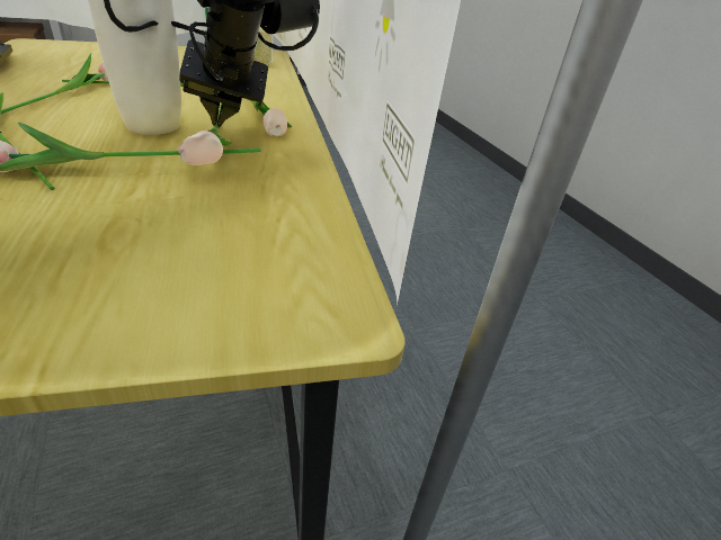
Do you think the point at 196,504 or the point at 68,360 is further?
the point at 196,504

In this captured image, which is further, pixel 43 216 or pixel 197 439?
pixel 197 439

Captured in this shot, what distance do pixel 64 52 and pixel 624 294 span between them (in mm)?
1862

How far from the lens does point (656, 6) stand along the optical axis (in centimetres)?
166.1

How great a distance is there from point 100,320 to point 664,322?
5.828 ft

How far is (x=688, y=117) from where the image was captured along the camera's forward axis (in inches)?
63.58

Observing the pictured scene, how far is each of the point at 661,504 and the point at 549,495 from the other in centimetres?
26.5

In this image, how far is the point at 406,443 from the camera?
1113mm

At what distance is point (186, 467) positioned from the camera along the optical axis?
1.015 m

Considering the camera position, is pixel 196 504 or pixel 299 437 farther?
pixel 299 437

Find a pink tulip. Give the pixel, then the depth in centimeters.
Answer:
(43,158), 50.9 centimeters

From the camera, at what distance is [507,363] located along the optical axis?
135.8 cm

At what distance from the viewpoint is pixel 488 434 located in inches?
45.45

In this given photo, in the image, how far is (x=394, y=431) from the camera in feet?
3.733

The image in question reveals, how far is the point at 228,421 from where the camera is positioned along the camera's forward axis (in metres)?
1.118

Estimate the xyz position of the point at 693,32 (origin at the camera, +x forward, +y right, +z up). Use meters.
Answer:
(1.559, 1.150, 0.823)

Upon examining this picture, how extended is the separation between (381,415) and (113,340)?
36.67 inches

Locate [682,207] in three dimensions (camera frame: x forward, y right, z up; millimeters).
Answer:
(1684, 1200, 233)
